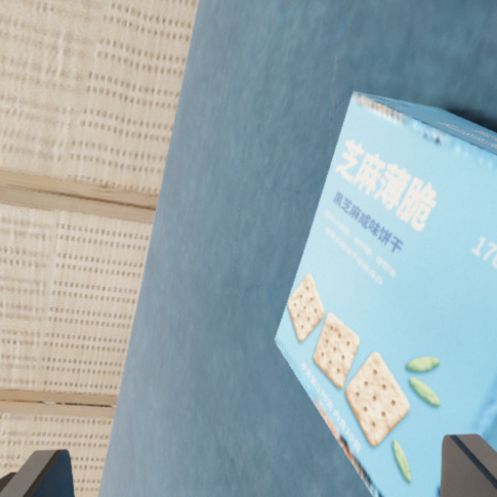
Please report the up or down distance, in the wrist camera image, between the gripper's pointing line and the surface at [395, 166]. Use centimetres.
Roughly 7.7 centimeters up.
Where does the surface at [395, 166] sit laterally compared with the fingertips? Use centimetres.
6.1 centimeters right.
Would the hand remain short of the surface at [395, 166] following a 6 centimeters forward move along its axis? True or false?
true
